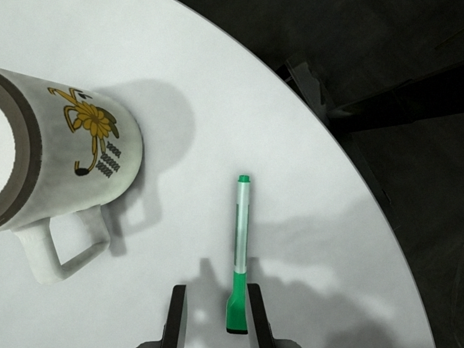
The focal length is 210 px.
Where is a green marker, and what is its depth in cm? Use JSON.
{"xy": [239, 231], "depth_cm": 16.3}
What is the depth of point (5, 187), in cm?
8.6
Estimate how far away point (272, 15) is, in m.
0.905
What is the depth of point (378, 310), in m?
0.170
